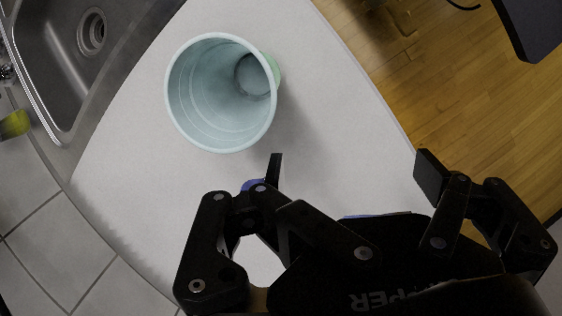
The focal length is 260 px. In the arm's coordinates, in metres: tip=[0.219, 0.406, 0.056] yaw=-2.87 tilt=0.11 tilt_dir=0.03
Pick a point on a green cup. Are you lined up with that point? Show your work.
Green cup: at (222, 113)
Spot straight below the gripper: (340, 107)
Error right in the picture ≈ -0.115 m
Error up in the picture ≈ 0.011 m, after correcting for the viewing angle (in raw pixels, the point is below the landing spot)
Picture right, in the arm's axes = (cos(yaw), sin(yaw)) = (cos(-2.87), sin(-2.87)) = (-0.963, -0.268)
Picture up, in the arm's axes = (-sin(yaw), cos(yaw)) = (0.268, -0.963)
Move = error right × picture right + error up × picture up = -0.115 × (-0.963, -0.268) + 0.011 × (0.268, -0.963) = (0.114, 0.020) m
Goal = tip + move = (0.219, 0.406) + (0.114, 0.020) = (0.333, 0.426) m
Length of the move = √(0.114² + 0.020²) = 0.116 m
Lined up (within 0.02 m)? 0.116 ≥ 0.02, so no
